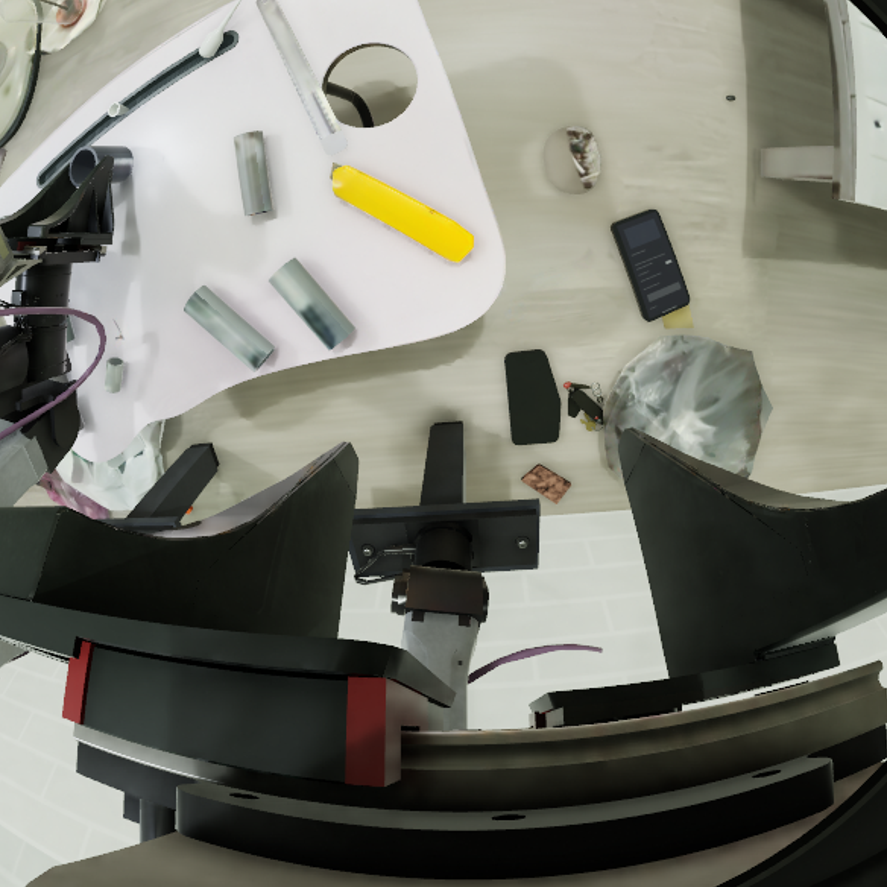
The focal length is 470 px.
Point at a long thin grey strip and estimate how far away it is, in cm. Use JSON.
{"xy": [331, 128], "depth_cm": 32.2}
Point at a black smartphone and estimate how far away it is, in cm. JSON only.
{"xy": [662, 274], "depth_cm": 61.5}
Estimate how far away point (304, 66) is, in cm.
28.7
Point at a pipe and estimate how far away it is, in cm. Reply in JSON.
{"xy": [249, 166], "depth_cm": 31.5}
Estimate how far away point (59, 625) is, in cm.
3.1
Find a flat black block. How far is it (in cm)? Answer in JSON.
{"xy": [526, 406], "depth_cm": 73.3}
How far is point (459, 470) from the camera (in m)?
0.627
